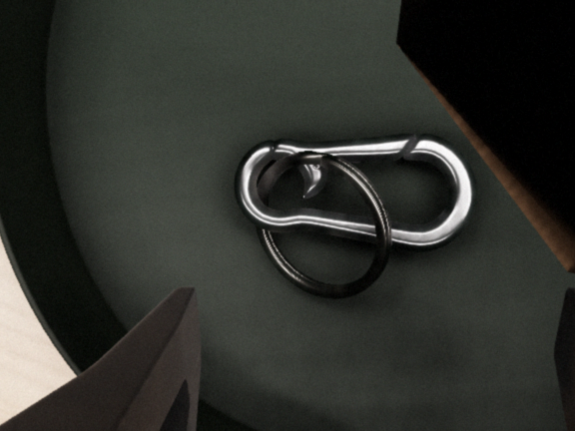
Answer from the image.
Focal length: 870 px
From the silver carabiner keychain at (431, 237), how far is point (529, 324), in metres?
0.030
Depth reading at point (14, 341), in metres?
0.192
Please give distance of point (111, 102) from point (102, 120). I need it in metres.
0.004
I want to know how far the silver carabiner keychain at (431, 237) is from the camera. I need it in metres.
0.167
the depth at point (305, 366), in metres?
0.183
